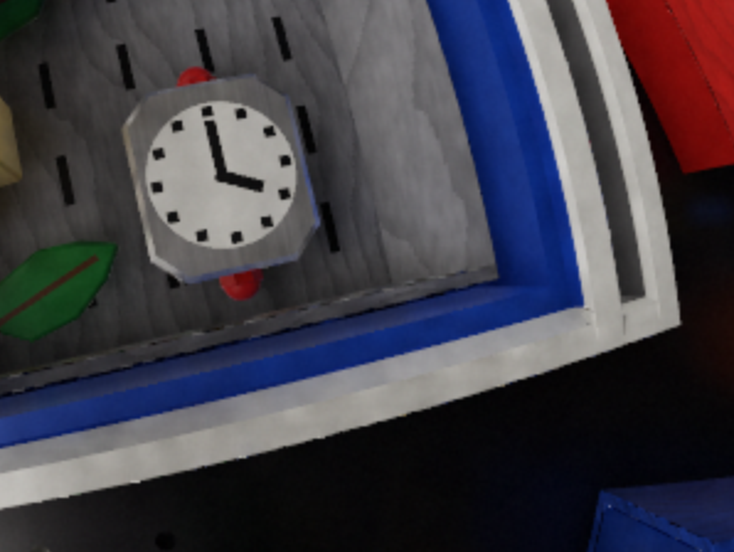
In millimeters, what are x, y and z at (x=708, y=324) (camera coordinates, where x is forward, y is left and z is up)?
(177, -110, -12)

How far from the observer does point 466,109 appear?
0.397 ft

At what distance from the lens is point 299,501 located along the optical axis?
13.5cm

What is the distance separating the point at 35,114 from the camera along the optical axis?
0.103 meters

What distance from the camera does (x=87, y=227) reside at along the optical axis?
106 millimetres

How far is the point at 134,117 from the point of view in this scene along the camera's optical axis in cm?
9.0

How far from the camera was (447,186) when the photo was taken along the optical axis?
0.397 ft

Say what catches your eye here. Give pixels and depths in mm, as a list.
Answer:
- red box (730, 16): 130 mm
- leaf (52, 277): 100 mm

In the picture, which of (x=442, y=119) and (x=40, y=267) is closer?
(x=40, y=267)

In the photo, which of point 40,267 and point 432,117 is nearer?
point 40,267

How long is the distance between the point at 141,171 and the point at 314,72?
46 mm

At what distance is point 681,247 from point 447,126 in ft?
0.322

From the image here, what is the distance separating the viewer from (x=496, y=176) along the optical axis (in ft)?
0.385

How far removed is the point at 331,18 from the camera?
0.122 m

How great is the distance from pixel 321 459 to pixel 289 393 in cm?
5.2

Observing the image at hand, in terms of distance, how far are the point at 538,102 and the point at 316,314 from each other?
2.16 inches

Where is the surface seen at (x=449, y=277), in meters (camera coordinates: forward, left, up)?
(0.117, -0.016, 0.000)
